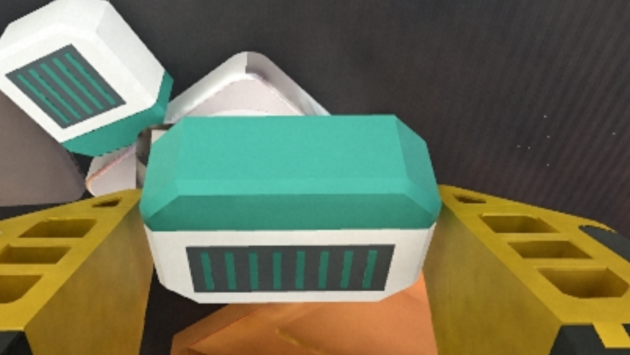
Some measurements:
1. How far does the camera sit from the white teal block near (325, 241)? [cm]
About 12.1 centimetres.
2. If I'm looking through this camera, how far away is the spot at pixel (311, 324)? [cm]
About 34.0 centimetres.
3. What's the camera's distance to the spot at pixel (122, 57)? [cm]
About 18.3 centimetres.
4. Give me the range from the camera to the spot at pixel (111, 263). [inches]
About 4.1 inches.
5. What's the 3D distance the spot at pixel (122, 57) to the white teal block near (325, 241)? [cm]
About 10.3 centimetres.
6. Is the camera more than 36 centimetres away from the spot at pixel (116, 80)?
No.
